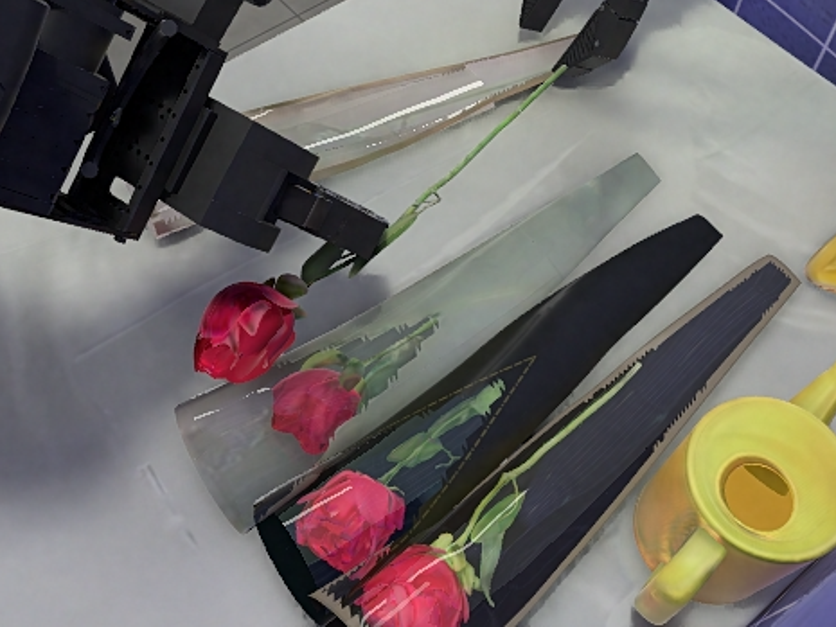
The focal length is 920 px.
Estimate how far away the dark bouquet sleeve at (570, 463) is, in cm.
60.2
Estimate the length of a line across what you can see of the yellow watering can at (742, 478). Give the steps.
Real size ≈ 10.0 cm
Endpoints: (715, 406), (780, 578)
Apparent size = √((780 - 715)² + (578 - 406)²) = 184 px
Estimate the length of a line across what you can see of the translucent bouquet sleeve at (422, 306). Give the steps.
Real size ≈ 36.8 cm
Endpoints: (201, 477), (586, 181)
Apparent size = √((586 - 201)² + (477 - 181)²) = 486 px
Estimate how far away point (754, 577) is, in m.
0.521
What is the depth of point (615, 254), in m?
0.724
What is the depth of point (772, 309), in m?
0.696
